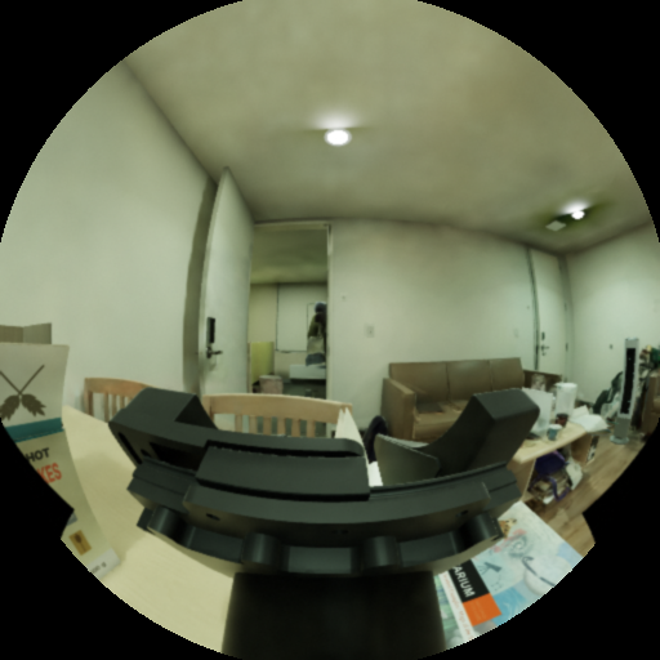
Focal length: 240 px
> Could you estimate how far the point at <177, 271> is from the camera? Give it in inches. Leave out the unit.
53.3
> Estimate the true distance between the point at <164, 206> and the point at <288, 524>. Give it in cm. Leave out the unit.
171.0
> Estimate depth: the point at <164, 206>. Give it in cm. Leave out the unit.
109.7
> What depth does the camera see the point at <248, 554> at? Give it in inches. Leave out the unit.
0.9
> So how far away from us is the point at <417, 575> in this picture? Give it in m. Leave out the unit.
0.029
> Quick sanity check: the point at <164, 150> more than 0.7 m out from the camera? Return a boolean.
true
